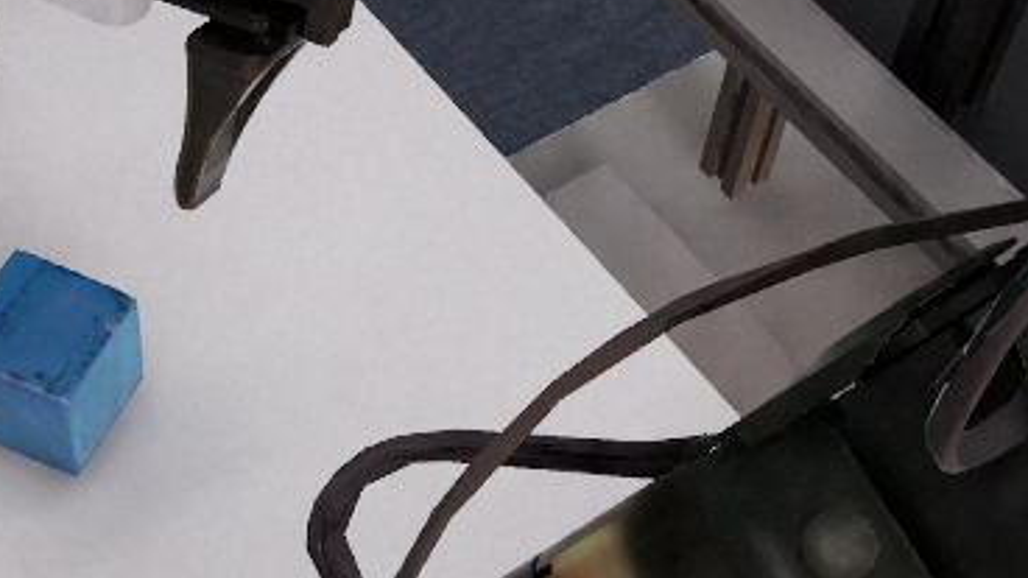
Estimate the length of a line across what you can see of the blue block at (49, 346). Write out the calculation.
Real size ≈ 6.9 cm
Opposite edges: (4, 446), (82, 274)
Size in pixels = √((82 − 4)² + (446 − 274)²) = 189 px
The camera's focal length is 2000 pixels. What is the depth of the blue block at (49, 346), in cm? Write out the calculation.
Distance = focal length × real size ÷ size in pixels = 2000 × 6.9 ÷ 189 = 73.0 cm
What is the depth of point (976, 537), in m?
0.360
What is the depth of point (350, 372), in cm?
75.2
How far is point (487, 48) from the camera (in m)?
1.876
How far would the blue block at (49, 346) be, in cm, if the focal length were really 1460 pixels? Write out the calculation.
Distance = focal length × real size ÷ size in pixels = 1460 × 6.9 ÷ 189 = 53.3 cm
